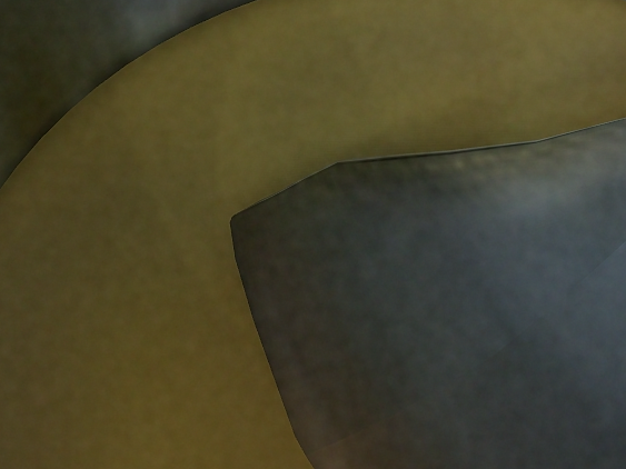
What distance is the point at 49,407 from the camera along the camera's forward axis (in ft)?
1.604

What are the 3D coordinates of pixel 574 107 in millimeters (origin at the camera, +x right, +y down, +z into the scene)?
(37, -18, 507)

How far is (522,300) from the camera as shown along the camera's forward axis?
476 millimetres

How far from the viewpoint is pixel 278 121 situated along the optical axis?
508 millimetres

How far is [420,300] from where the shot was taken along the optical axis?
1.581 feet

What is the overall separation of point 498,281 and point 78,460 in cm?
6.2

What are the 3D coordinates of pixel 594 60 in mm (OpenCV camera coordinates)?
(40, -25, 510)

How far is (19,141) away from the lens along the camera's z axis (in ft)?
1.655

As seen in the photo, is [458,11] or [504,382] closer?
[504,382]

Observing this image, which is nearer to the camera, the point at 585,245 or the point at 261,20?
the point at 585,245

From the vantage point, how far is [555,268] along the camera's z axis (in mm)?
474

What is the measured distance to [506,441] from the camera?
0.473 m

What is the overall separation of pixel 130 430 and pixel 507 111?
71 millimetres

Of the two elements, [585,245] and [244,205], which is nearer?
[585,245]

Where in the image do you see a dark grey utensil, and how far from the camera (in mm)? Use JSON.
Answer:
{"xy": [507, 309], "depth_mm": 476}

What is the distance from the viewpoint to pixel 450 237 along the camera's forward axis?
48.2 centimetres

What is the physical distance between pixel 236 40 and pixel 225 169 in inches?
0.83

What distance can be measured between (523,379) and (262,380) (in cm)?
3.8
